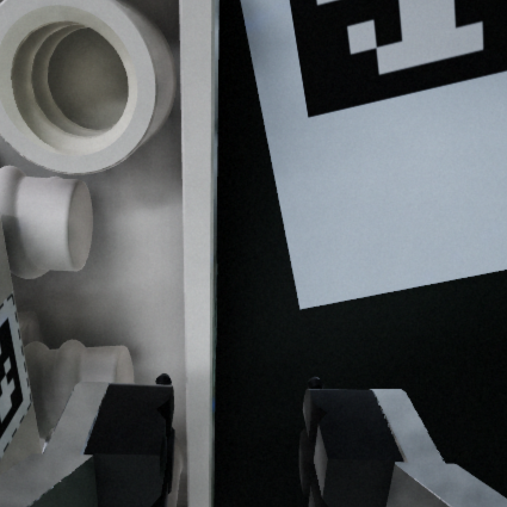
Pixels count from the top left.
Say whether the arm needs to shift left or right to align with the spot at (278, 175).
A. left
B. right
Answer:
B.
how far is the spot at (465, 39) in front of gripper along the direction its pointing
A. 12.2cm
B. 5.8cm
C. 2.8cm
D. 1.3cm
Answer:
B.
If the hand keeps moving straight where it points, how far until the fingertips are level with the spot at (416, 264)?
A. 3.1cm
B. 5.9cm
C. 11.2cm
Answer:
B.
